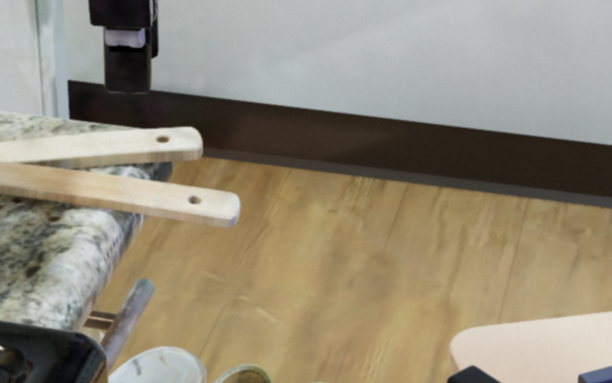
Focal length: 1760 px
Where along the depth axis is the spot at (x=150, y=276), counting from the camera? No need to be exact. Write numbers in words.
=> Two hundred forty centimetres
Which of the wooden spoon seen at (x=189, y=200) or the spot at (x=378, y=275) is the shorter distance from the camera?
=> The wooden spoon seen at (x=189, y=200)
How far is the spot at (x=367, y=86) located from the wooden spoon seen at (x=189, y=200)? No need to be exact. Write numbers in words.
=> One hundred sixty-eight centimetres
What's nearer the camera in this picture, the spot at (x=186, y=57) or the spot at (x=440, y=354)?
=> The spot at (x=440, y=354)
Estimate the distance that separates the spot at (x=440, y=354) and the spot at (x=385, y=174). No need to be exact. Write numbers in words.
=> Forty-five centimetres
